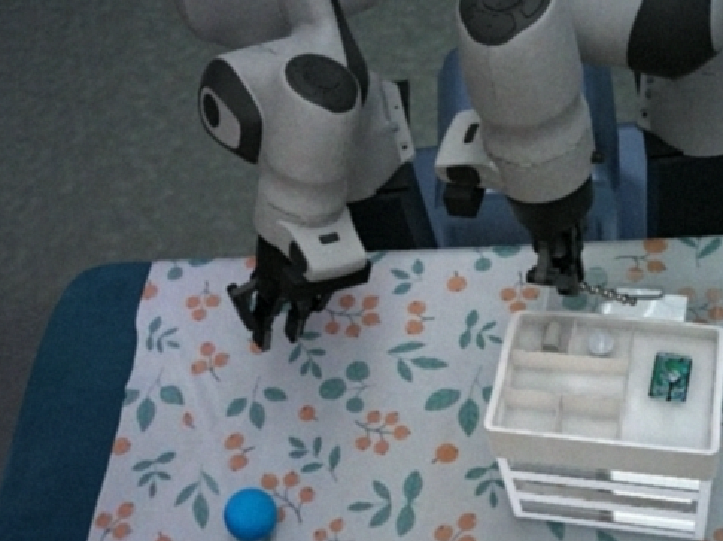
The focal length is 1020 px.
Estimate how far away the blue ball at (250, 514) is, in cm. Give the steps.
Real span ≈ 6.2 cm
Edges: (223, 514), (277, 514)
Apparent span = 277 - 223 = 54 px
Distance from the camera = focal length · real span / apparent span = 1020 · 6.2 / 54 = 117.1 cm
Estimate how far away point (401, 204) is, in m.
1.46
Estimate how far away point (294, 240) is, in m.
0.99
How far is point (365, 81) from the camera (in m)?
1.04
